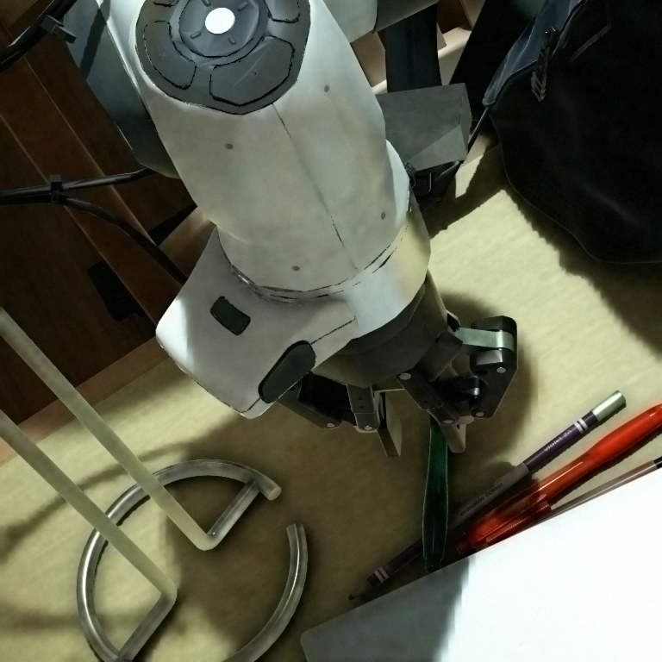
The z-distance from the camera to the green pen located at 431,530 is nine hundred seventy millimetres.
Relative to the camera, the violet pencil located at 589,418 sits at a depth of nine hundred eighty-nine millimetres.
The image puts the silver holder located at 70,400 at a depth of eight hundred fifty-seven millimetres.
